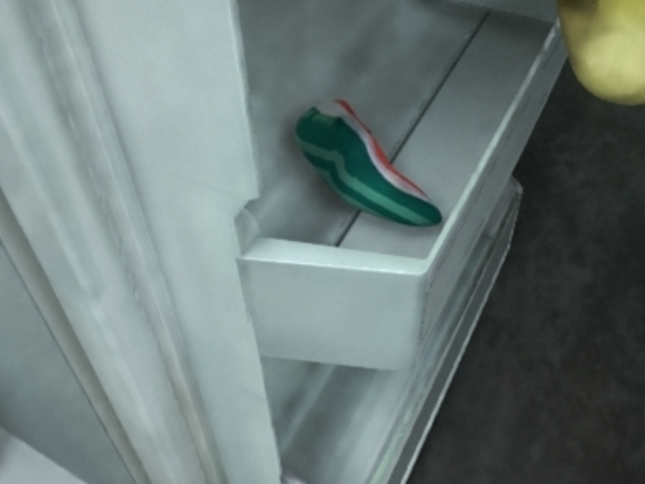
Q1. distance camera the surface at (x=569, y=379)
Use inches. Number only.
A1. 39.8

Q2. Between the surface at (x=431, y=83) and the surface at (x=457, y=78), what's the distance? Use inches. Number only.
A2. 1.0

Q3. Is the surface at (x=457, y=78) nearer the camera than the surface at (x=553, y=184), or is it the reverse?
A3. surface at (x=457, y=78)

Q4. how far away is the surface at (x=340, y=230) from the camera in this shot
Use inches. Number only.
A4. 18.8

Q5. Tell me the distance from the camera to the surface at (x=431, y=83). Use inches. Number only.
A5. 22.6

Q6. How far is the surface at (x=602, y=387) from me, looking through this camera? Use inches. Number only.
A6. 39.4

Q7. How far off is the surface at (x=127, y=99) from whoever took this picture? Use inches. Number only.
A7. 11.6

